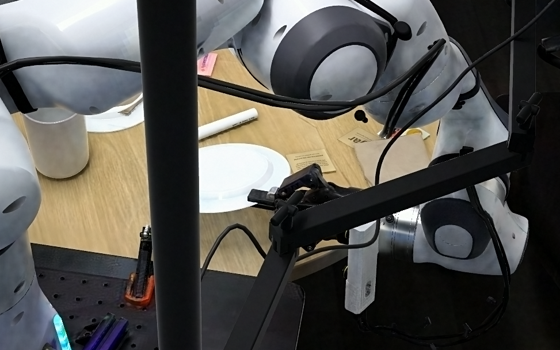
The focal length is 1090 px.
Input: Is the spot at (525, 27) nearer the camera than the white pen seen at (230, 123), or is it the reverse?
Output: the spot at (525, 27)
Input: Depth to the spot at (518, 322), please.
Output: about 2.33 m
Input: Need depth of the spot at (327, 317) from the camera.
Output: about 2.32 m
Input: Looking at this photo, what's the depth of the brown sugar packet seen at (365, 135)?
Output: about 1.66 m
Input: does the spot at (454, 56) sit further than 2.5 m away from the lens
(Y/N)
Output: N
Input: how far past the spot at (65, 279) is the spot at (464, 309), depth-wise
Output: about 1.11 m
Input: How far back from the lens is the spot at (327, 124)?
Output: about 1.68 m
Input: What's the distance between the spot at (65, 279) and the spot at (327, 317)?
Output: about 1.15 m
